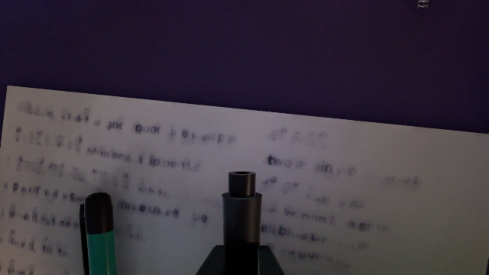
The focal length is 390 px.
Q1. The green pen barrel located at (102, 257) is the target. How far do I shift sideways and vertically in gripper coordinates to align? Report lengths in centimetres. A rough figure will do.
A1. Left 6 centimetres, down 4 centimetres

